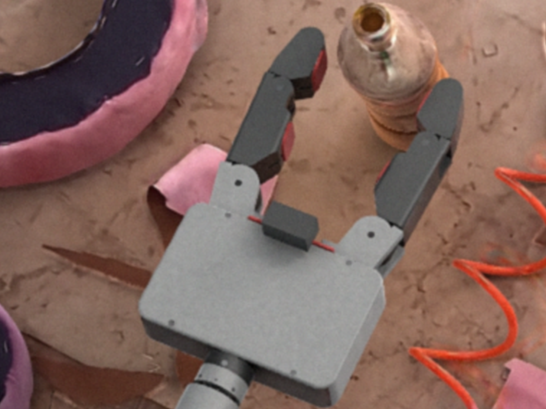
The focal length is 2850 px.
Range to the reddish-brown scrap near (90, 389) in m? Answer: 2.52 m
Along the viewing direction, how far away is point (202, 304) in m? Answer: 2.30 m
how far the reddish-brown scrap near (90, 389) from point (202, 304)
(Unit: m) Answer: 0.26 m
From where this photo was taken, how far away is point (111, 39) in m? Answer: 2.54 m
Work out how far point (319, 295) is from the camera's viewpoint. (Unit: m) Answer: 2.30 m
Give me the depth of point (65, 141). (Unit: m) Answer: 2.53 m
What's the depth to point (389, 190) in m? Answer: 2.34 m
